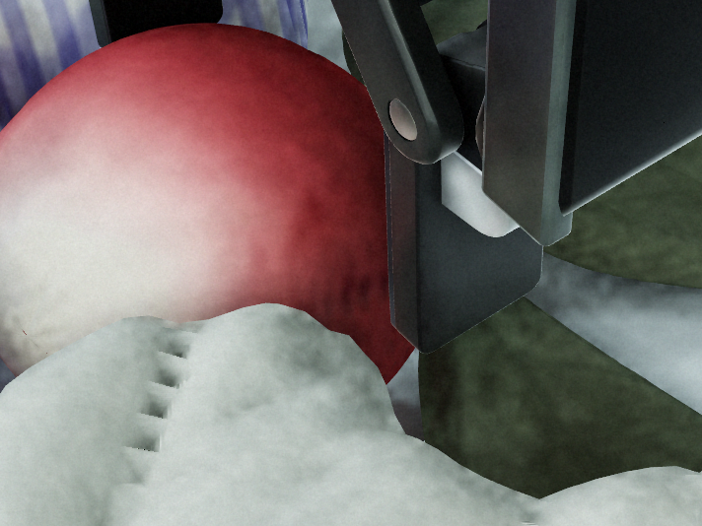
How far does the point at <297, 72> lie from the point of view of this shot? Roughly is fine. It's 22 cm away.
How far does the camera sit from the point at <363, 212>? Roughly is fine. Its depth is about 22 cm.
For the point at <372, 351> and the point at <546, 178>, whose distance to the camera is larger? That would be the point at <372, 351>.
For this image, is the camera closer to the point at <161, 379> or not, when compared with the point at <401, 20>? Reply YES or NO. NO.
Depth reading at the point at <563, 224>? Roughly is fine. Depth: 15 cm.
